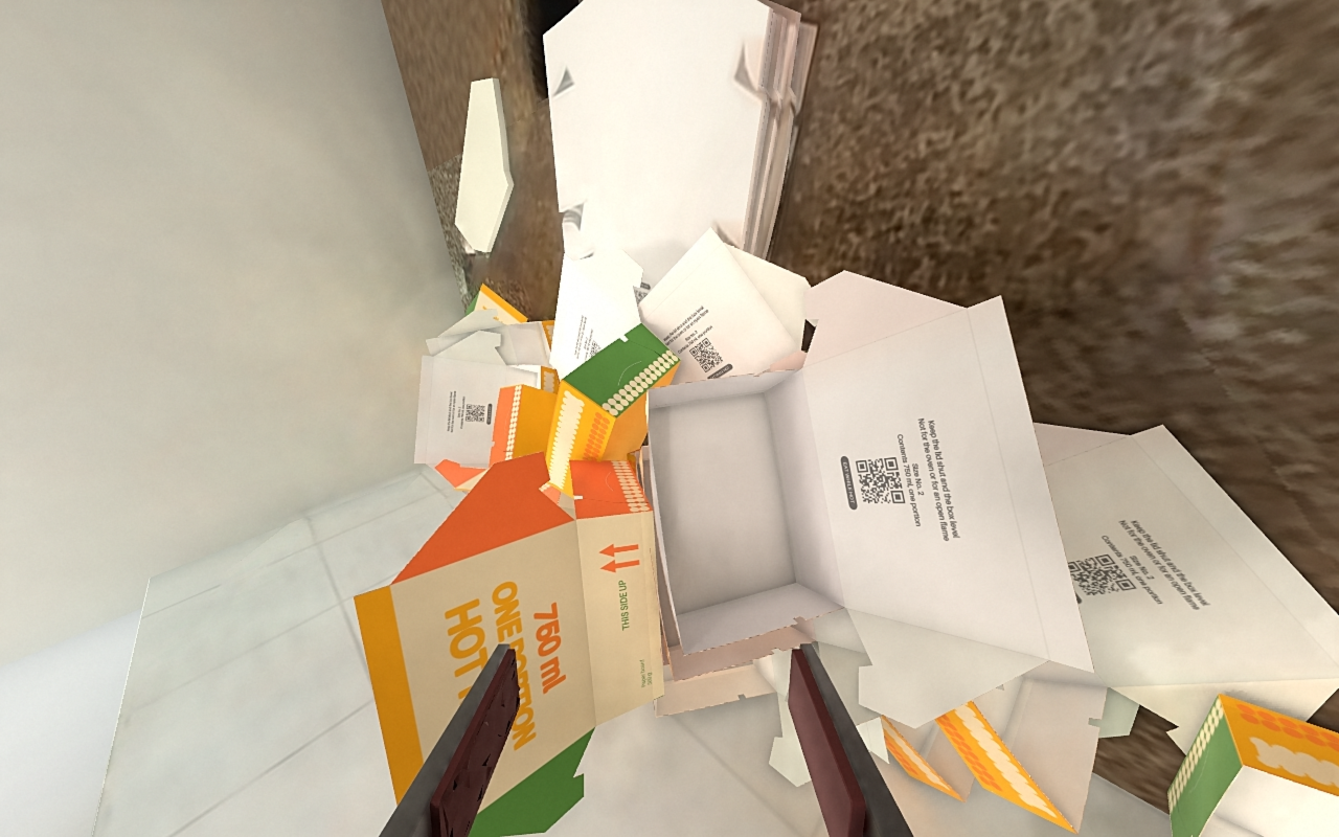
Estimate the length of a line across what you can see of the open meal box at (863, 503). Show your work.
Actual size ≈ 23.1 cm
Edge pixels: (660, 554), (1041, 459)
Apparent size = √((1041 - 660)² + (554 - 459)²) = 393 px
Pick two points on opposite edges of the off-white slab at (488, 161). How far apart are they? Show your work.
Actual size ≈ 27.1 cm
Edge pixels: (478, 250), (498, 78)
Apparent size = √((498 - 478)² + (250 - 78)²) = 173 px
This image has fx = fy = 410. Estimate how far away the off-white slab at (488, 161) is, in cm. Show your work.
Depth = focal length · actual size / apparent size = 410 · 27.1 / 173 = 64.2 cm
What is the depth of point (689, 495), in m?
0.321
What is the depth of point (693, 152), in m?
0.368
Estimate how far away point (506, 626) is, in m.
0.257
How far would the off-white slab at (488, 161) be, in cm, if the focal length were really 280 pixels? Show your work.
Depth = focal length · actual size / apparent size = 280 · 27.1 / 173 = 43.9 cm
